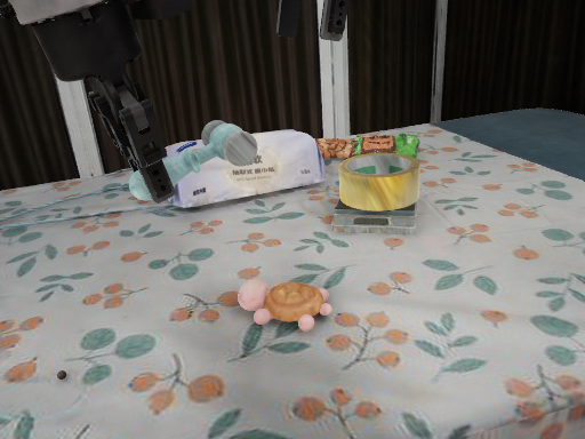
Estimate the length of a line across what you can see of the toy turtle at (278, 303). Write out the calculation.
Actual span ≈ 8.5 cm
Edge pixels: (237, 297), (331, 311)
Span in pixels = sqrt((331 - 237)^2 + (311 - 297)^2) = 95 px
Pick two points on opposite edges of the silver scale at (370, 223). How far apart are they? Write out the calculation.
Actual span ≈ 9.8 cm
Edge pixels: (334, 214), (417, 217)
Span in pixels = sqrt((417 - 334)^2 + (217 - 214)^2) = 83 px
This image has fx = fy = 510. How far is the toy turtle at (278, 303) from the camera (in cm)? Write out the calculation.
Distance = focal length * actual span / span in pixels = 510 * 8.5 / 95 = 45.6 cm
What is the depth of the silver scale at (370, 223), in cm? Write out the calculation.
Distance = focal length * actual span / span in pixels = 510 * 9.8 / 83 = 60.2 cm
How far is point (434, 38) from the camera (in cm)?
139.4
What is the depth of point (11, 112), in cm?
97.1
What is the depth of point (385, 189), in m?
0.592
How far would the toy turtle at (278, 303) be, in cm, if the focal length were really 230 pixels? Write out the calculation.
Distance = focal length * actual span / span in pixels = 230 * 8.5 / 95 = 20.6 cm
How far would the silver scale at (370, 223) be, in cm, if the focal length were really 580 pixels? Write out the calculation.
Distance = focal length * actual span / span in pixels = 580 * 9.8 / 83 = 68.5 cm
